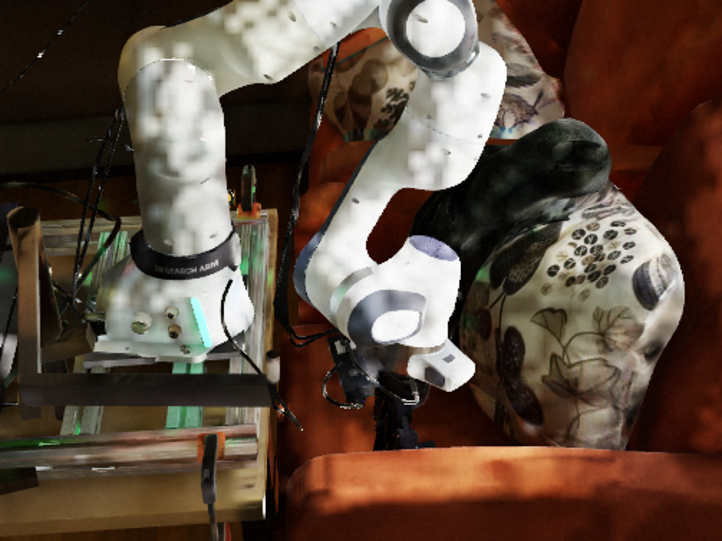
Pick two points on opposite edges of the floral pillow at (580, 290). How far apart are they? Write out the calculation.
Actual size ≈ 39.6 cm
Edge pixels: (517, 440), (622, 193)
Apparent size = √((622 - 517)² + (440 - 193)²) = 268 px
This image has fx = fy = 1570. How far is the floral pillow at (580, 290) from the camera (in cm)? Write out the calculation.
Distance = focal length × actual size / apparent size = 1570 × 39.6 / 268 = 232.0 cm
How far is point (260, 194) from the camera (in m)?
3.80
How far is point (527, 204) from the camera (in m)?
2.28
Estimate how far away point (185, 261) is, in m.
1.96
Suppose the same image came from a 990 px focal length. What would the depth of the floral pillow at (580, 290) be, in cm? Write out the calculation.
Distance = focal length × actual size / apparent size = 990 × 39.6 / 268 = 146.3 cm
